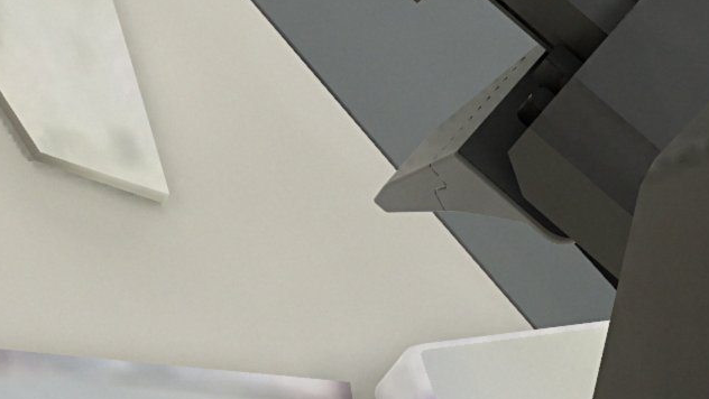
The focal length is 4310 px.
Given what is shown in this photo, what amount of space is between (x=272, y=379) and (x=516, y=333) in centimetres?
6.0

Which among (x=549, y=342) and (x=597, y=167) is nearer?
(x=597, y=167)

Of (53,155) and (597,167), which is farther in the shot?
(53,155)

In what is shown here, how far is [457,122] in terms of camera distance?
2.814ft

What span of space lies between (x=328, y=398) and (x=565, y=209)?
6.88 inches

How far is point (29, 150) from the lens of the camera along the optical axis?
0.979 metres

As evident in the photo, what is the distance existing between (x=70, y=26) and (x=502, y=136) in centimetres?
20.4

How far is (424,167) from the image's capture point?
0.841 meters

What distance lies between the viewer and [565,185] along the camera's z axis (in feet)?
2.633

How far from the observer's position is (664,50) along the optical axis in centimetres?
80.5

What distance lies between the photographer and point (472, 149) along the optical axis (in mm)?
818

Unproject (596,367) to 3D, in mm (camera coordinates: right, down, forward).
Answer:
(56, 39, 992)

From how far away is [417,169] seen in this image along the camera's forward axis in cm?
84.6

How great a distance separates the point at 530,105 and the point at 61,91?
196mm

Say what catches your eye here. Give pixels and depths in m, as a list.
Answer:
- flat white slab (28, 5): 0.999 m

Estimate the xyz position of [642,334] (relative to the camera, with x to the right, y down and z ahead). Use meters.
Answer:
(0.034, 0.016, 0.502)

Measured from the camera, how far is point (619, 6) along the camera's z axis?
81.3 cm
